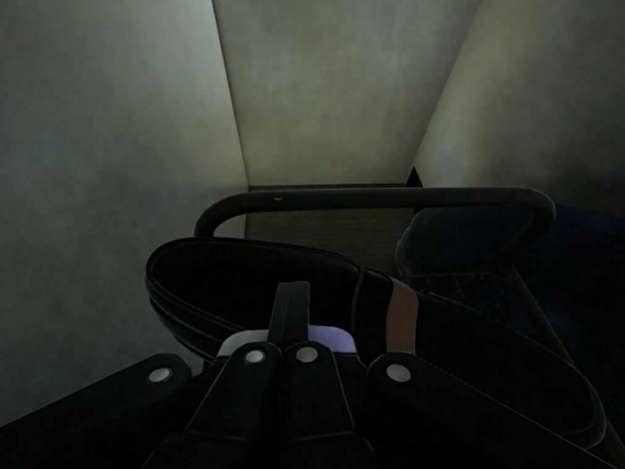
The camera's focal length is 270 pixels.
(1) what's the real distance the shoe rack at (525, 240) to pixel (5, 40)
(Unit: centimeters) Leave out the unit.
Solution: 38.6
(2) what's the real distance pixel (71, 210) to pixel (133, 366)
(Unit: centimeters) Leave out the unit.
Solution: 19.3
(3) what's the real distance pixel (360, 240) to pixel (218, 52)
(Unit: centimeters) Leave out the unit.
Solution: 64.6
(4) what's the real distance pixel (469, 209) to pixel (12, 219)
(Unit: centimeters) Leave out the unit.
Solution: 56.9
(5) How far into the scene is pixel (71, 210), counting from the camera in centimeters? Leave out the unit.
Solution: 19.1
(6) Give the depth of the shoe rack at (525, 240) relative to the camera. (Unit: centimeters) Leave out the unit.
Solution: 24.2
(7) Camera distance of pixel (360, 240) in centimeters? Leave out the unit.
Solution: 91.5
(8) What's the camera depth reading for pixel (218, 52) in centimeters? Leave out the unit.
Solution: 62.8
